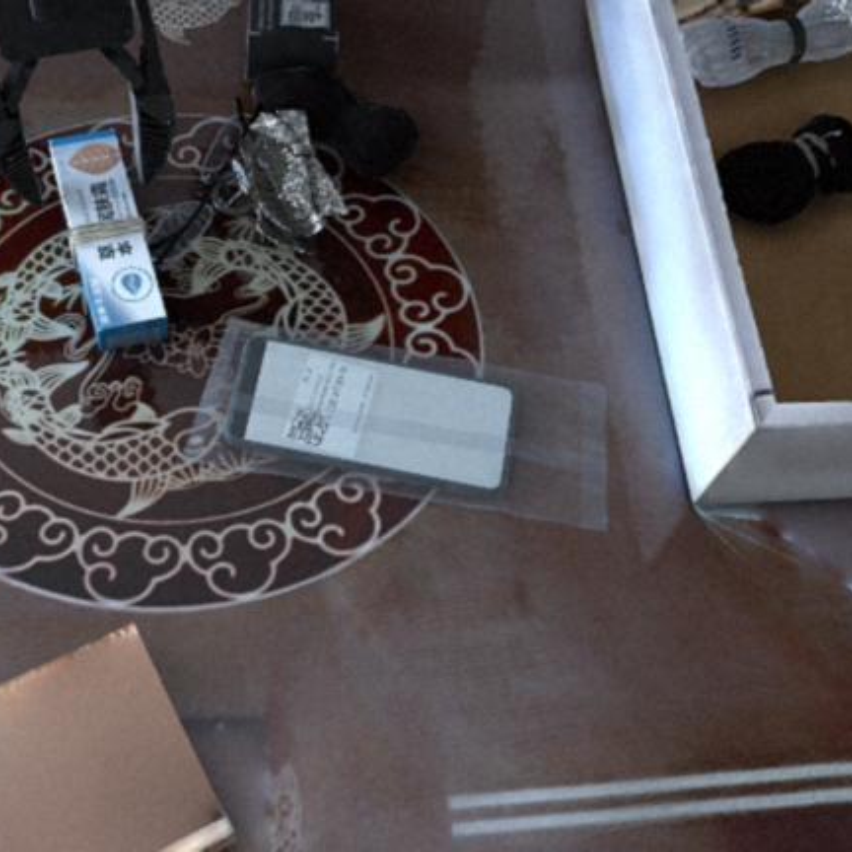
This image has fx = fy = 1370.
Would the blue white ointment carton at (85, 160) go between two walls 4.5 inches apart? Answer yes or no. yes
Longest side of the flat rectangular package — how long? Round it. approx. 10 inches
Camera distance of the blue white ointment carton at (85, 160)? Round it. approx. 34 inches
